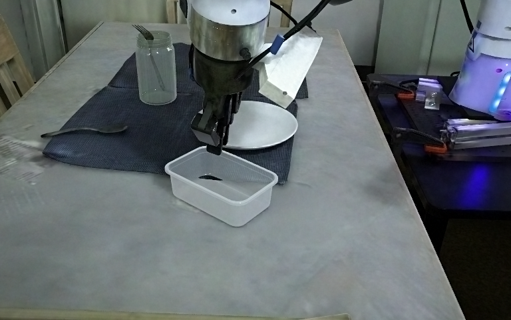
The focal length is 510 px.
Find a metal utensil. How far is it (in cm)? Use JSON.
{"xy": [106, 130], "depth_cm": 94.0}
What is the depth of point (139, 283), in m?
0.61
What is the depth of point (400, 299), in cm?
60.3
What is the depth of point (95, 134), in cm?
93.6
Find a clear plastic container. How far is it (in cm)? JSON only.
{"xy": [251, 188], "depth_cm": 78.1}
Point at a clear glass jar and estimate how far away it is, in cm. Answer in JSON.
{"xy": [158, 71], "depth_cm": 101.5}
